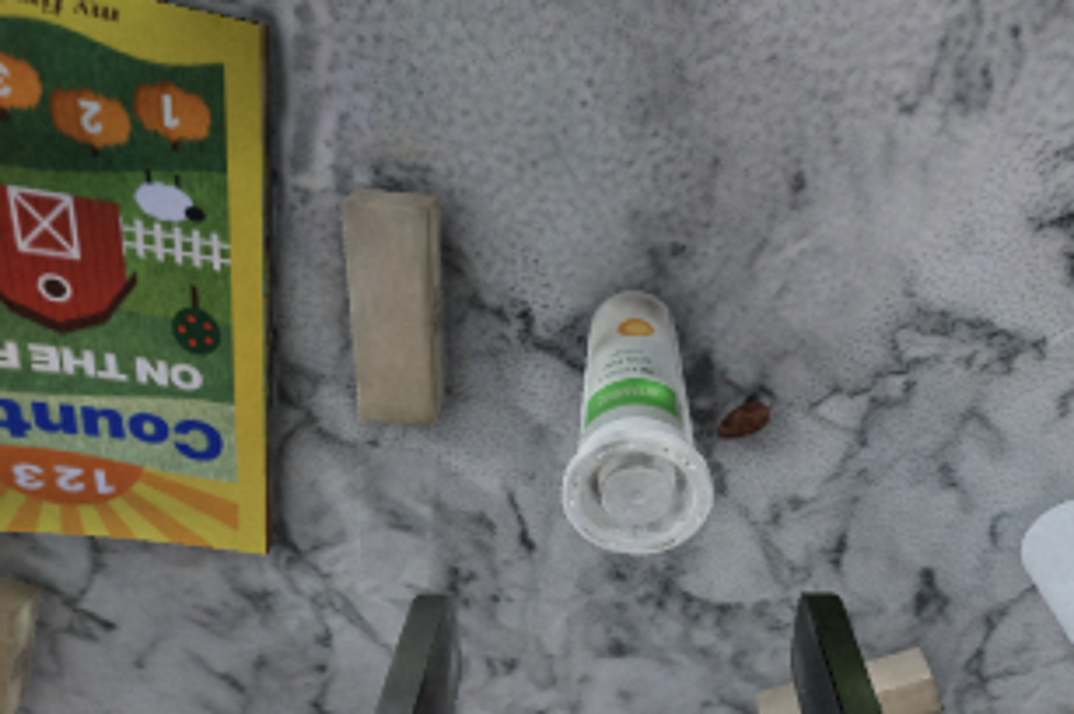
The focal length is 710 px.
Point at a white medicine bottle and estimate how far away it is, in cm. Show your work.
Pixel: (634, 330)
Edge pixels: (584, 372), (681, 366)
Size in the image = sqrt((681 - 584)**2 + (372 - 366)**2) = 97 px
True size ~ 2.7 cm
Depth = focal length * true size / size in the image = 710 * 2.7 / 97 = 19.8 cm
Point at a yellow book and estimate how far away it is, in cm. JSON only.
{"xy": [64, 330], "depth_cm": 22.4}
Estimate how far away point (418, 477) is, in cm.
26.4
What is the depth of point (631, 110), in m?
0.204
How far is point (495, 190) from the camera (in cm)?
21.5
